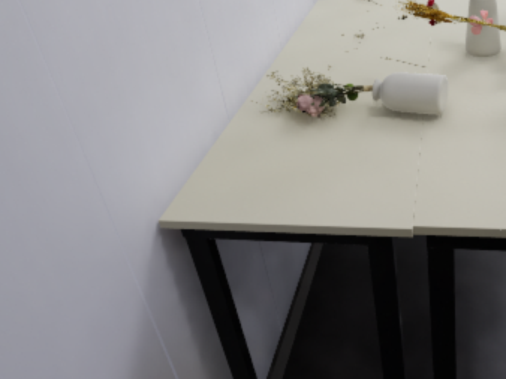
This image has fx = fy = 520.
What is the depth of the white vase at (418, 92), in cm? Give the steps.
Actual size: about 14.5 cm
Edge pixels: (373, 89), (447, 95)
Size in the image = sqrt((447 - 373)^2 + (95 - 89)^2) = 74 px
Distance = focal length * actual size / size in the image = 520 * 14.5 / 74 = 101.9 cm
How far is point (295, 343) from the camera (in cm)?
148.7
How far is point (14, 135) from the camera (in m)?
0.573
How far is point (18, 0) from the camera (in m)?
0.581
